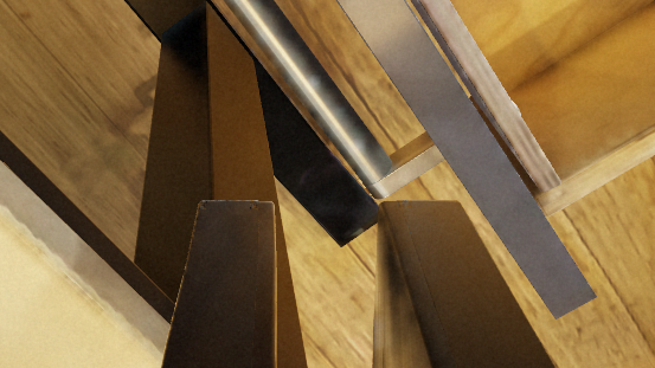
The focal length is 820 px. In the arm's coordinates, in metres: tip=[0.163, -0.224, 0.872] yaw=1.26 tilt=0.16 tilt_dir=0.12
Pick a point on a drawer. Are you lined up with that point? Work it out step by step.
Drawer: at (578, 38)
Going straight down, the gripper lands: above the picture
Error right in the picture ≈ 0.161 m
Error up in the picture ≈ -0.079 m
Picture right, in the arm's axes = (cos(yaw), sin(yaw)) = (cos(1.26), sin(1.26)) = (0.306, 0.952)
Picture up, in the arm's axes = (-sin(yaw), cos(yaw)) = (-0.952, 0.306)
Move = error right × picture right + error up × picture up = 0.161 × (0.306, 0.952) + (-0.079) × (-0.952, 0.306) = (0.124, 0.129) m
Goal = tip + move = (0.163, -0.224) + (0.124, 0.129) = (0.287, -0.095) m
Length of the move = √(0.124² + 0.129²) = 0.179 m
Lined up (within 0.02 m)? 0.179 ≥ 0.02, so no
